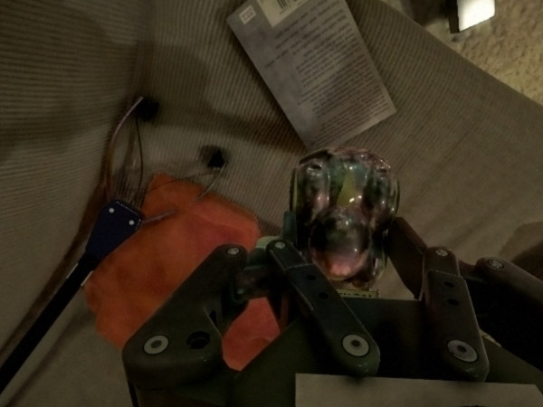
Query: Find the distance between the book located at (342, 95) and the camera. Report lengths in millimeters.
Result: It's about 320 millimeters away.
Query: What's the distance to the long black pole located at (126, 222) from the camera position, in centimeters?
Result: 36.9 centimeters from the camera.
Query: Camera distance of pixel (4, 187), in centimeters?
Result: Close to 29.0 centimeters.
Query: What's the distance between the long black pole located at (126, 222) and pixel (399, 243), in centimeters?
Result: roughly 33.0 centimeters
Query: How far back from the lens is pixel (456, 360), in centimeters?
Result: 6.3 centimeters from the camera.
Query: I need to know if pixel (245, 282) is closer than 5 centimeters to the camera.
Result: Nope.
